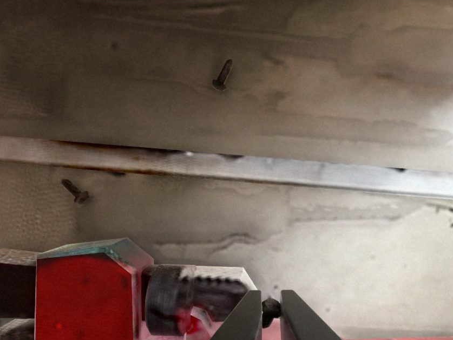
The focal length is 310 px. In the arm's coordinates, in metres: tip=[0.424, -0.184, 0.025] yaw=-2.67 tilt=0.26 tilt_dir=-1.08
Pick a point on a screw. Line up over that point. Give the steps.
Screw: pixel (78, 197)
Spot straight below the gripper: (265, 268)
Offset right in the picture ≈ -0.084 m
Offset up in the picture ≈ 0.034 m
Picture right, in the arm's axes = (cos(yaw), sin(yaw)) = (cos(-2.67), sin(-2.67)) = (-0.891, -0.454)
Picture up, in the arm's axes = (-sin(yaw), cos(yaw)) = (0.454, -0.891)
Move = offset right · picture right + offset up · picture up = -0.084 · (-0.891, -0.454) + 0.034 · (0.454, -0.891) = (0.090, 0.008) m
New position = tip + move = (0.424, -0.184) + (0.090, 0.008) = (0.514, -0.176) m
Distance to move = √(0.090² + 0.008²) = 0.090 m
Lined up to begin with (within 0.02 m)? 0.090 ≥ 0.02, so no
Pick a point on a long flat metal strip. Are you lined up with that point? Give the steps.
Long flat metal strip: pixel (303, 169)
Spot straight below the gripper: (265, 268)
Offset right in the picture ≈ 0.018 m
Offset up in the picture ≈ 0.046 m
Picture right, in the arm's axes = (cos(yaw), sin(yaw)) = (cos(-2.67), sin(-2.67)) = (-0.891, -0.454)
Picture up, in the arm's axes = (-sin(yaw), cos(yaw)) = (0.454, -0.891)
Move = offset right · picture right + offset up · picture up = 0.018 · (-0.891, -0.454) + 0.046 · (0.454, -0.891) = (0.005, -0.049) m
New position = tip + move = (0.424, -0.184) + (0.005, -0.049) = (0.429, -0.233) m
Distance to move = √(0.005² + (-0.049)²) = 0.049 m
Lined up (within 0.02 m)? 0.049 ≥ 0.02, so no
